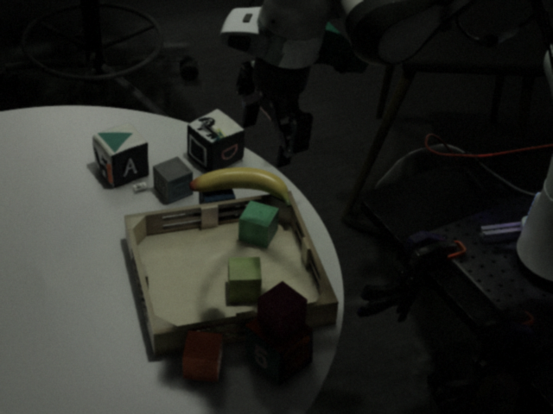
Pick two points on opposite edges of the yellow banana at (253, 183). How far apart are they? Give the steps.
Physical span ≈ 15.5 cm
Edge pixels: (201, 175), (288, 190)
Apparent span = √((288 − 201)² + (190 − 175)²) = 88 px
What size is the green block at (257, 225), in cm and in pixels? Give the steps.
Physical span ≈ 7.2 cm
Edge pixels: (252, 244), (264, 204)
Apparent span = √((264 − 252)² + (244 − 204)²) = 42 px
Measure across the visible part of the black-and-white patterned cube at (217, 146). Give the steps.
Physical span ≈ 10.5 cm
Edge pixels: (202, 116), (227, 166)
Apparent span = √((227 − 202)² + (166 − 116)²) = 56 px
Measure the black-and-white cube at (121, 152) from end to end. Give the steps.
Physical span ≈ 10.6 cm
Edge pixels: (112, 127), (132, 181)
Apparent span = √((132 − 112)² + (181 − 127)²) = 58 px
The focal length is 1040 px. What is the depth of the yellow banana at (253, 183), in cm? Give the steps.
Distance = focal length × physical span / apparent span = 1040 × 15.5 / 88 = 183.2 cm
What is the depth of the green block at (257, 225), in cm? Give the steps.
Distance = focal length × physical span / apparent span = 1040 × 7.2 / 42 = 178.3 cm
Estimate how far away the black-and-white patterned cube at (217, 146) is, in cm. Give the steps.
Distance = focal length × physical span / apparent span = 1040 × 10.5 / 56 = 195.0 cm
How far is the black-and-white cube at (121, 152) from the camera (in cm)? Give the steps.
Distance = focal length × physical span / apparent span = 1040 × 10.6 / 58 = 190.1 cm
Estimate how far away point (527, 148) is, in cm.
202.6
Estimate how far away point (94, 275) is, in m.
1.758
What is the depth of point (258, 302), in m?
1.555
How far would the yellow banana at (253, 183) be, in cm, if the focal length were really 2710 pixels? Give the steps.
Distance = focal length × physical span / apparent span = 2710 × 15.5 / 88 = 477.3 cm
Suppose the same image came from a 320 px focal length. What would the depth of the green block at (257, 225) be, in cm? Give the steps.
Distance = focal length × physical span / apparent span = 320 × 7.2 / 42 = 54.9 cm
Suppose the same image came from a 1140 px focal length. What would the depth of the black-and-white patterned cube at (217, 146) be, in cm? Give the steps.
Distance = focal length × physical span / apparent span = 1140 × 10.5 / 56 = 213.8 cm
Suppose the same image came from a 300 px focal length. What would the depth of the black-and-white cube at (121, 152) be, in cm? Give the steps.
Distance = focal length × physical span / apparent span = 300 × 10.6 / 58 = 54.8 cm
